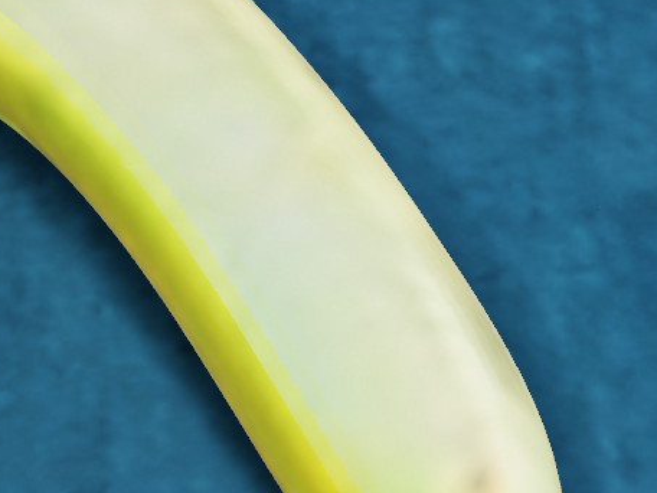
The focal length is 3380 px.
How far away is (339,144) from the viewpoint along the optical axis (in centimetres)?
45.0

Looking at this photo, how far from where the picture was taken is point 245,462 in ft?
1.49

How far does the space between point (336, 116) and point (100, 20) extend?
0.115 ft

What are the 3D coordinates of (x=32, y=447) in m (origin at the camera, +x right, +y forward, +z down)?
(-0.040, 0.457, 0.027)

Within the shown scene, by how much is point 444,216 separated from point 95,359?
0.174ft

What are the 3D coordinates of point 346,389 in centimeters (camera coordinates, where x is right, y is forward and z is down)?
(0.2, 43.1, 1.8)

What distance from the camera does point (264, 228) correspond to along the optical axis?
442 mm

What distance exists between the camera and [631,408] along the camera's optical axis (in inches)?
17.83

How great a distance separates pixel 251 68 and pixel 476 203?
4.1 cm

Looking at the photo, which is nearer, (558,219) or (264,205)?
(264,205)

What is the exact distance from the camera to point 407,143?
48.2 centimetres

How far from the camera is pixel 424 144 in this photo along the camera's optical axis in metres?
0.48

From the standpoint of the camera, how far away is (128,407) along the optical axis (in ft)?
1.51

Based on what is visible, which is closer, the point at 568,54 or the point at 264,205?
the point at 264,205

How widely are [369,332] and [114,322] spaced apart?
0.163ft

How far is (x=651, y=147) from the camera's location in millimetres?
478

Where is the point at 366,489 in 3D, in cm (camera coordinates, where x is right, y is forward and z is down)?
(0.5, 42.6, 3.1)

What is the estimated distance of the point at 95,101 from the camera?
1.502 ft

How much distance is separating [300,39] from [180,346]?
0.06 metres

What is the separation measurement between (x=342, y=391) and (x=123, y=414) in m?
0.04
